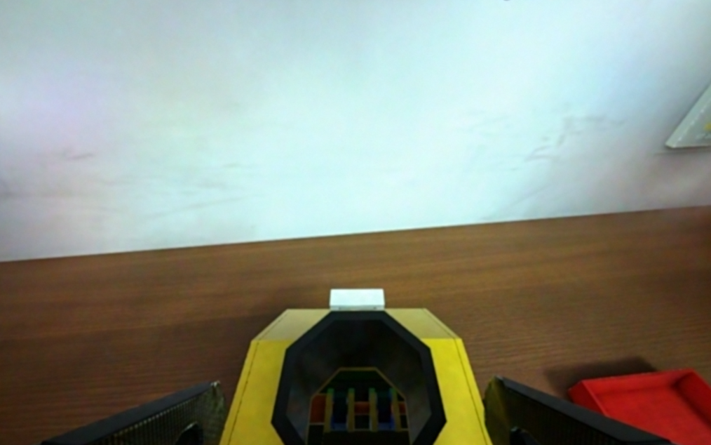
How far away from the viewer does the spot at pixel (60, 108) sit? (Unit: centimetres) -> It's 29.9 cm away.
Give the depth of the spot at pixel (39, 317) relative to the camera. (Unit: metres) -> Estimated at 0.344 m.
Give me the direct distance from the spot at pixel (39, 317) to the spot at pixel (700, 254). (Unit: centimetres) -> 98.3 cm
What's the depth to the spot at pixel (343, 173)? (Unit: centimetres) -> The depth is 39.1 cm.
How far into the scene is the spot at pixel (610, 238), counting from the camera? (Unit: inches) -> It's roughly 17.8 in from the lens.
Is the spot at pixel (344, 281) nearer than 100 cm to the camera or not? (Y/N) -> Y
